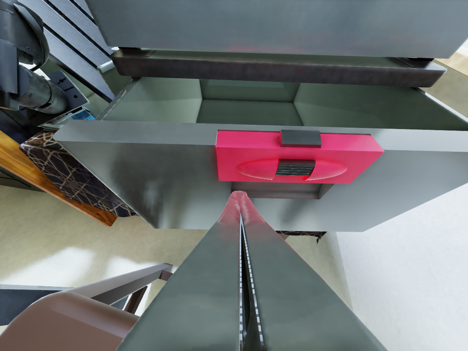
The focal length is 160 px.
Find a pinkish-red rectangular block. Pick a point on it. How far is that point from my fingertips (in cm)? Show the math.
Where the fingertips would meet: at (238, 200), depth ~ 9.5 cm
Pinkish-red rectangular block: at (251, 165), depth ~ 10.0 cm
Forward = object depth - fingertip depth = 10.0 - 9.5 = 0.5 cm
Right of the fingertips ~ 0.8 cm
Down from the fingertips ~ -2.1 cm
Straight-line distance = sqrt(forward**2 + right**2 + down**2) = sqrt(0.5**2 + 0.8**2 + (-2.1)**2) = 2.3 cm
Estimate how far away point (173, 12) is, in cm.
11.2
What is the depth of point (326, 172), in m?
0.102
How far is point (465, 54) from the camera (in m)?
0.285
